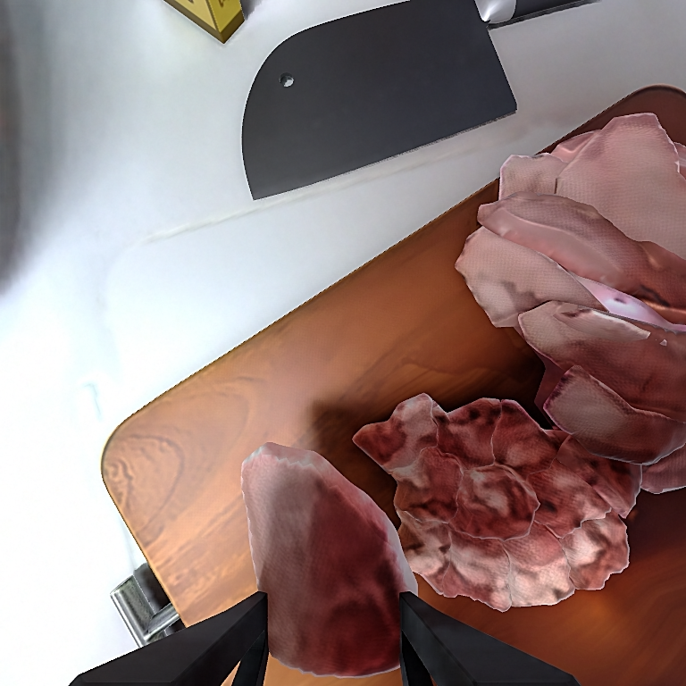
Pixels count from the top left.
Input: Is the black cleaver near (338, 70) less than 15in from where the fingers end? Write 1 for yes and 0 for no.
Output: 1
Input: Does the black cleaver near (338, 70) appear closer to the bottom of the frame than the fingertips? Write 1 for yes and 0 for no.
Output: 0
